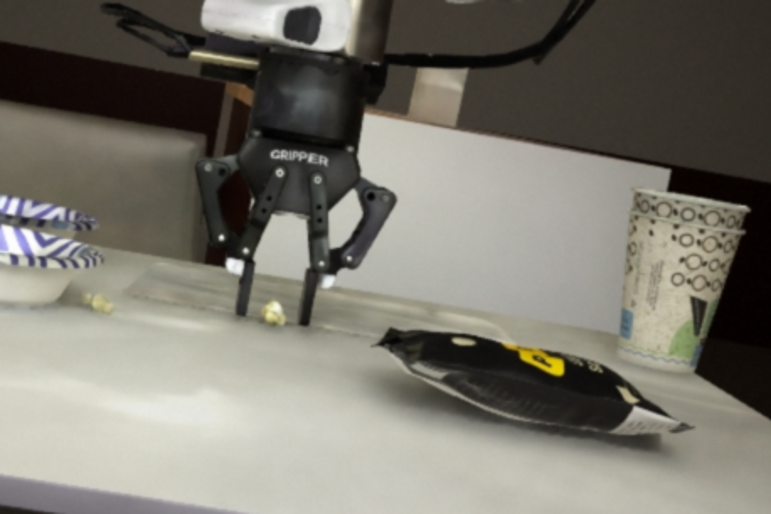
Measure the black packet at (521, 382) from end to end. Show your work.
Real size ≈ 14.8 cm
Edges: (392, 356), (664, 411)
Apparent size = sqrt((664 - 392)^2 + (411 - 356)^2) = 278 px
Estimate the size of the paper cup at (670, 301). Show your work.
Real size ≈ 11.3 cm
Edges: (659, 368), (685, 222)
Apparent size = sqrt((685 - 659)^2 + (368 - 222)^2) = 148 px
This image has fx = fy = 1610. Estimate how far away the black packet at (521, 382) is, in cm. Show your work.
Distance = focal length * real size / apparent size = 1610 * 14.8 / 278 = 85.7 cm
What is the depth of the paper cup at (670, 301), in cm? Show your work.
Distance = focal length * real size / apparent size = 1610 * 11.3 / 148 = 122.9 cm
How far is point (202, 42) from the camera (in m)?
1.24
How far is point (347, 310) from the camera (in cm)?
121.9
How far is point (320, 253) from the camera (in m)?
1.08
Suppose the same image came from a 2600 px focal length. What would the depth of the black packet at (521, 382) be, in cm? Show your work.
Distance = focal length * real size / apparent size = 2600 * 14.8 / 278 = 138.4 cm
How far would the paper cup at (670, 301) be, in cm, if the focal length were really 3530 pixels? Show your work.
Distance = focal length * real size / apparent size = 3530 * 11.3 / 148 = 269.5 cm
